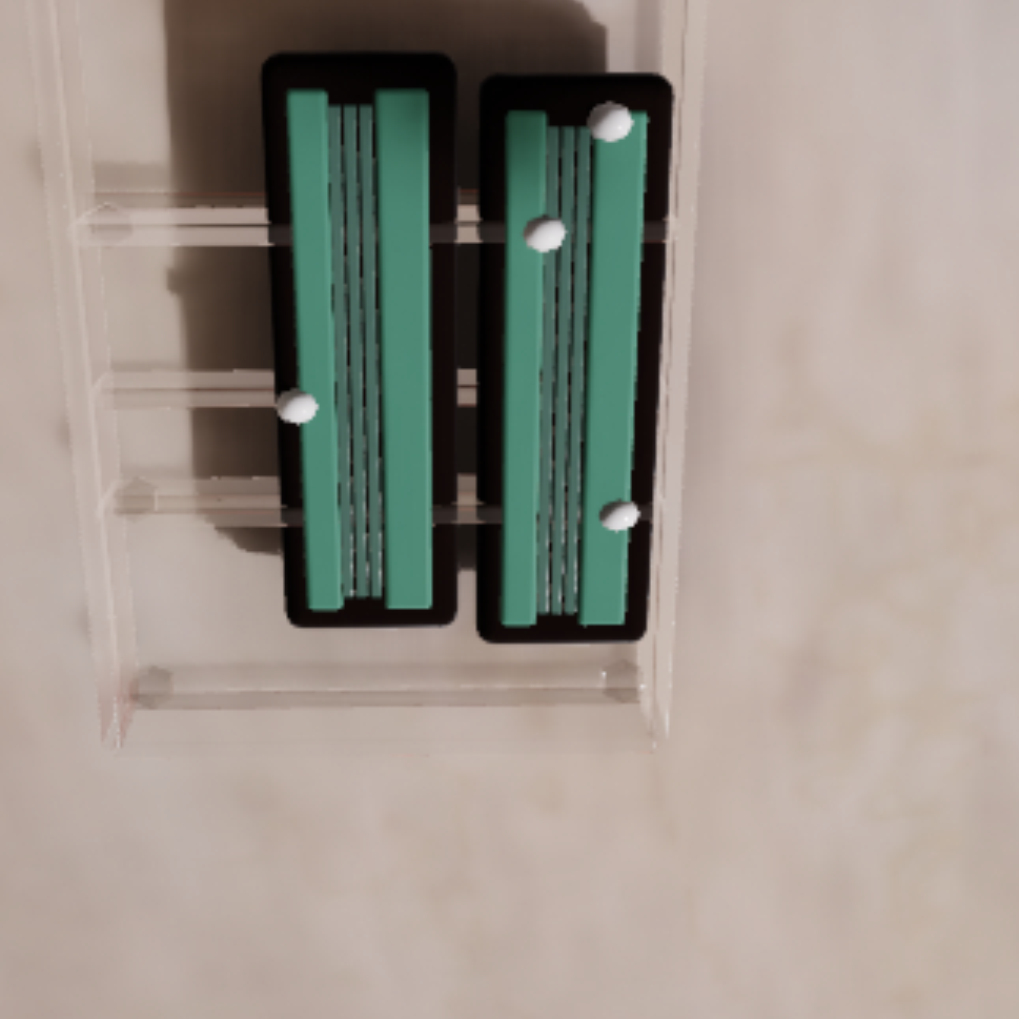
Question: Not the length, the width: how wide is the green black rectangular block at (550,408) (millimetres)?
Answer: 13 millimeters

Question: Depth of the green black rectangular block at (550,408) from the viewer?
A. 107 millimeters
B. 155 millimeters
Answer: A

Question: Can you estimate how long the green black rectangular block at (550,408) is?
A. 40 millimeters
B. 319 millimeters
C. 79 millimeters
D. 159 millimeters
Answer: A

